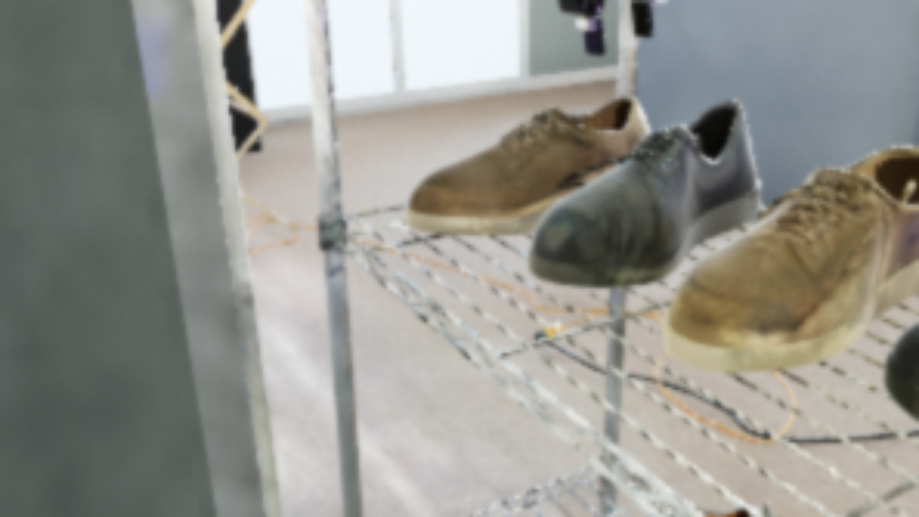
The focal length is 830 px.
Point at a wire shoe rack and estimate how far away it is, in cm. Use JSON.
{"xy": [345, 388], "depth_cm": 89.6}
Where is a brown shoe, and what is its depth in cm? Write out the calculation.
Location: (861, 249)
Endpoints: (767, 209), (862, 336)
Size in pixels = sqrt((862 - 767)^2 + (336 - 209)^2) = 159 px
Real size ≈ 10.9 cm
Depth = focal length * real size / size in pixels = 830 * 10.9 / 159 = 56.9 cm
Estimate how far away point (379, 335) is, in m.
1.871
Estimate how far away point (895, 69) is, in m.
2.018
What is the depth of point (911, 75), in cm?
202.3
